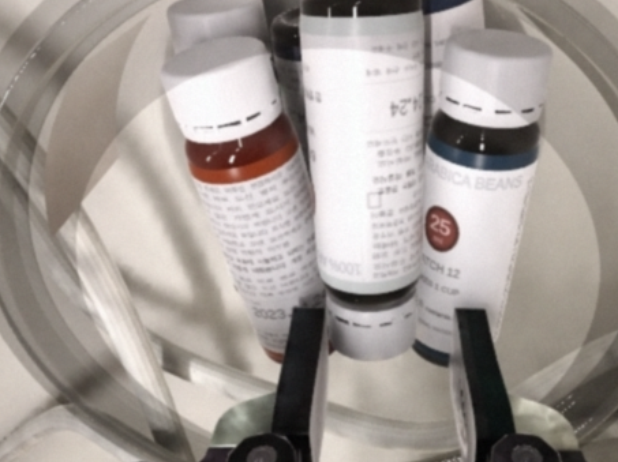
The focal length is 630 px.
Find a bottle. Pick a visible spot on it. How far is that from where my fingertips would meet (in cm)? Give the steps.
Where the fingertips would meet: pixel (388, 337), depth ≈ 15.0 cm
Bottle: pixel (360, 108), depth ≈ 11.8 cm
Forward = object depth - fingertip depth = 11.8 - 15.0 = -3.2 cm
Right of the fingertips ≈ -0.6 cm
Down from the fingertips ≈ -4.7 cm
Straight-line distance = √(forward² + right² + down²) = √((-3.2)² + (-0.6)² + (-4.7)²) = 5.7 cm
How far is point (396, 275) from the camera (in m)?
0.135
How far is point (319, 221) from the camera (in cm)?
13.4
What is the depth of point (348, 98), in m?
0.118
